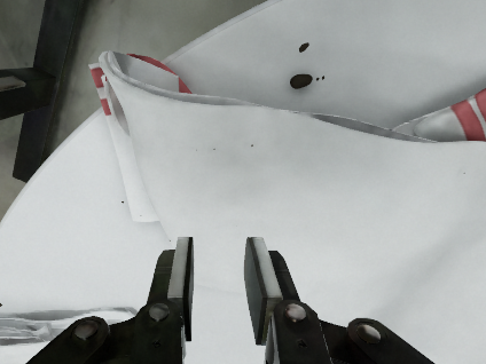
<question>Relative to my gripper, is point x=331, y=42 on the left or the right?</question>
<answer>right</answer>
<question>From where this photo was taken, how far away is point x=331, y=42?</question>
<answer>5.7 inches</answer>
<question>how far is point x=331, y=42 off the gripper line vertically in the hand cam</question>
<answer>up: 3.2 inches</answer>
